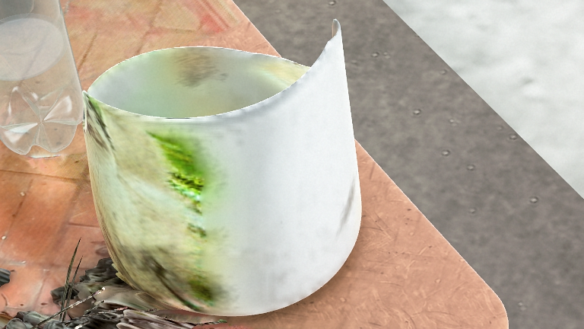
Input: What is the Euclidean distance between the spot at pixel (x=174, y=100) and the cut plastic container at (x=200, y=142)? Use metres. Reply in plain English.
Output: About 0.2 m.
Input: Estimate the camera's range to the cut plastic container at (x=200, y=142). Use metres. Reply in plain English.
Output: 1.4 m.
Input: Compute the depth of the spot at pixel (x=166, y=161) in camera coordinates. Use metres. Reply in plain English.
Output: Approximately 1.4 m.
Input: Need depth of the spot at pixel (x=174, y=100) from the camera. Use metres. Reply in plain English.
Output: I'd say 1.6 m.
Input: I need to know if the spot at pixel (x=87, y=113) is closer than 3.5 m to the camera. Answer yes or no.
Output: yes
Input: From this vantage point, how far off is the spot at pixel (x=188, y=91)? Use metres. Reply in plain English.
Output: About 1.6 m.
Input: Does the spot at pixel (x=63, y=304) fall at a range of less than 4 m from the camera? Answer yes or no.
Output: yes
